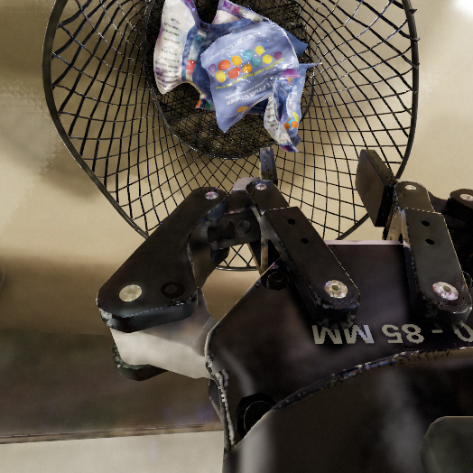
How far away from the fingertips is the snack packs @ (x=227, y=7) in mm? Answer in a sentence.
The gap from the gripper tips to the snack packs @ (x=227, y=7) is around 124 mm.
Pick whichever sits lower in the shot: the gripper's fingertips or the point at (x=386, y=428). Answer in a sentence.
The point at (x=386, y=428) is lower in the shot.
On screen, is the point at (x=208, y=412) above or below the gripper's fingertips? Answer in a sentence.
The point at (x=208, y=412) appears below the gripper's fingertips in the shot.
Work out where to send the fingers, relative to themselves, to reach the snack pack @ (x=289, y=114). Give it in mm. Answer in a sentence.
Relative to the jaws and in their own frame, the snack pack @ (x=289, y=114) is 8 mm to the left, 11 mm up and 52 mm forward.
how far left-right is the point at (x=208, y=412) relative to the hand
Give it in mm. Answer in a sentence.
The left-right offset of the point at (x=208, y=412) with respect to the end effector is 97 mm to the left.
